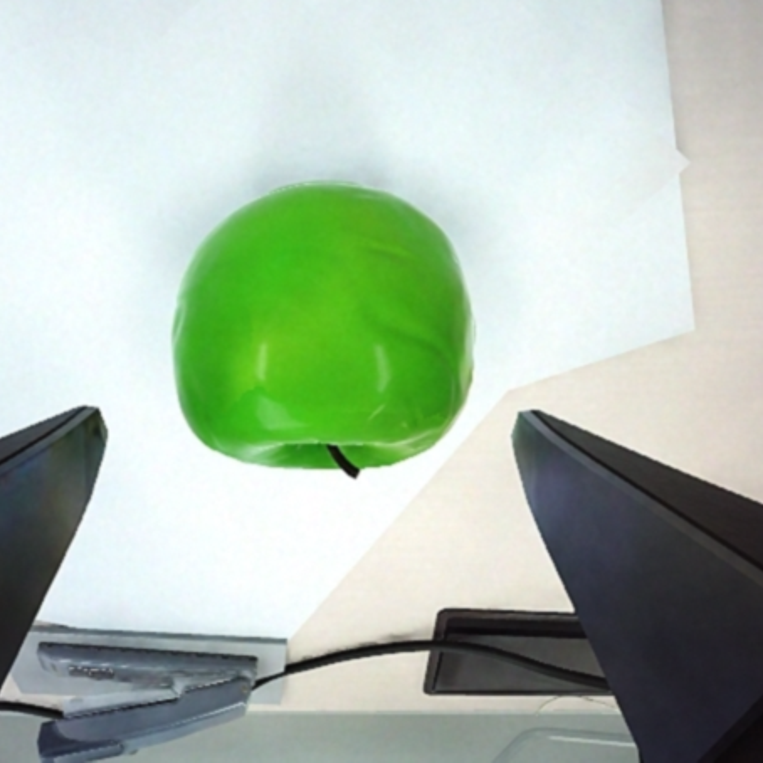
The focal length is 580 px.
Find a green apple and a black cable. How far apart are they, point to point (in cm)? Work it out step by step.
Green apple: at (378, 315), depth ≈ 11.9 cm
Black cable: at (291, 668), depth ≈ 37.4 cm
Offset across the image ≈ 20.8 cm
Depth offset = 37.4 - 11.9 = 25.5 cm
Total distance = √(offset across the image² + depth offset²) = √(20.8² + 25.5²) = 32.9 cm
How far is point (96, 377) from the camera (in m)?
0.227
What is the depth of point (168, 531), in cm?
28.9
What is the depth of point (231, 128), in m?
0.167
